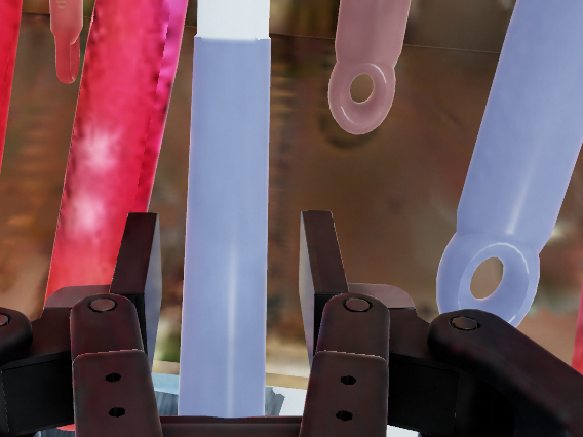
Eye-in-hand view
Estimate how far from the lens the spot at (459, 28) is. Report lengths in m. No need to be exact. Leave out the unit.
0.47
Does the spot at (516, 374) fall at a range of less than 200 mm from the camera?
yes
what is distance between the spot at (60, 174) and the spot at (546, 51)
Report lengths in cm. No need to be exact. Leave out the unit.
19
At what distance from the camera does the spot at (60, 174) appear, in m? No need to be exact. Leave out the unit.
0.33
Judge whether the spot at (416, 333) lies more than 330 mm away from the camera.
no
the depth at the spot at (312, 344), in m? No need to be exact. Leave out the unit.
0.19
